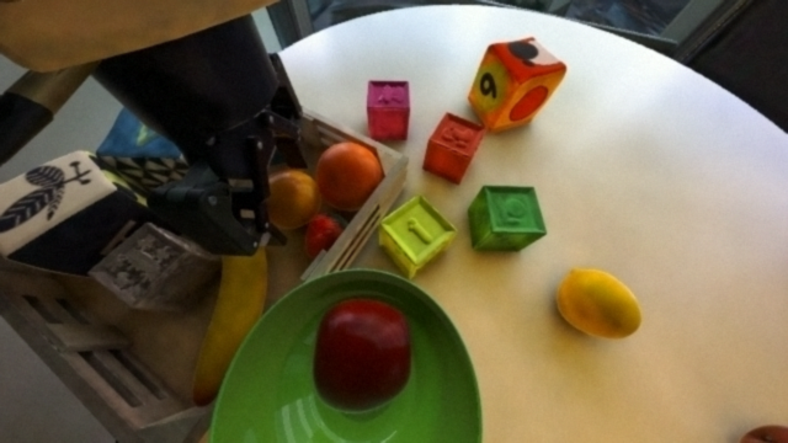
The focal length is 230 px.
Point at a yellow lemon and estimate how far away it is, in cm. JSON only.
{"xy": [585, 297], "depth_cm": 20.3}
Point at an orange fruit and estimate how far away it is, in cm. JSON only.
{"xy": [335, 177], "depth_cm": 22.3}
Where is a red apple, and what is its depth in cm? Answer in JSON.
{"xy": [361, 378], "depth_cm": 14.5}
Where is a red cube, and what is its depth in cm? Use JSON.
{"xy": [459, 145], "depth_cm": 26.4}
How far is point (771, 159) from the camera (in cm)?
33.8
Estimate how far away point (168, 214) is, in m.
0.116
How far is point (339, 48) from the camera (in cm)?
42.8
